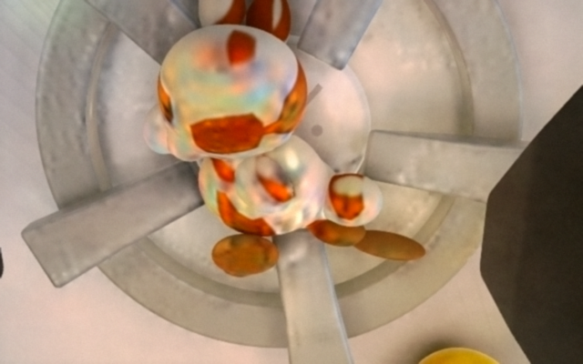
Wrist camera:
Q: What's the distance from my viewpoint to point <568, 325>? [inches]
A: about 2.5 in
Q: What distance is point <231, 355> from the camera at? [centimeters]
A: about 21.2 cm
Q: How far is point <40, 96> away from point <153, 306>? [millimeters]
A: about 66 mm
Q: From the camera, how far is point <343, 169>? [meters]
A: about 0.184 m
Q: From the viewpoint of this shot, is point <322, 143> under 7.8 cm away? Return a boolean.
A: false
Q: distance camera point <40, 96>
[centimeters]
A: about 17.9 cm
